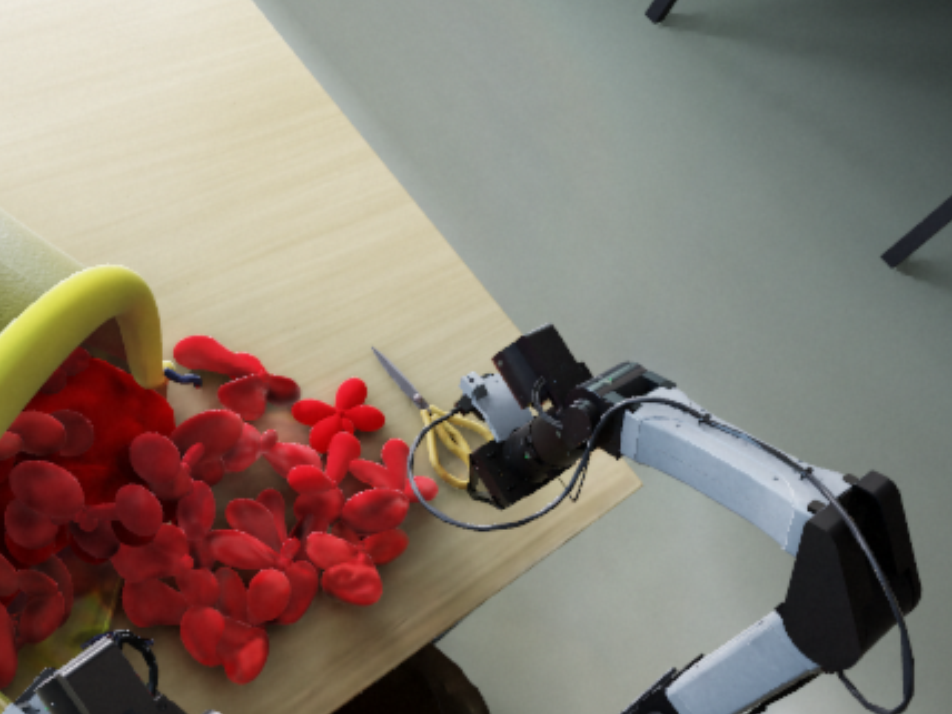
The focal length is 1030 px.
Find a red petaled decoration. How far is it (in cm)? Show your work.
Pixel: (58, 492)
Edge pixels: (11, 501), (161, 521)
Size in the image = √((161 − 11)² + (521 − 501)²) = 151 px
Physical size ≈ 13.3 cm
Depth = focal length × physical size ÷ size in the image = 1030 × 13.3 ÷ 151 = 90.7 cm
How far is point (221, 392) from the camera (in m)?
1.145
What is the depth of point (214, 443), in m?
1.053
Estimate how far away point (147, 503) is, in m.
0.940
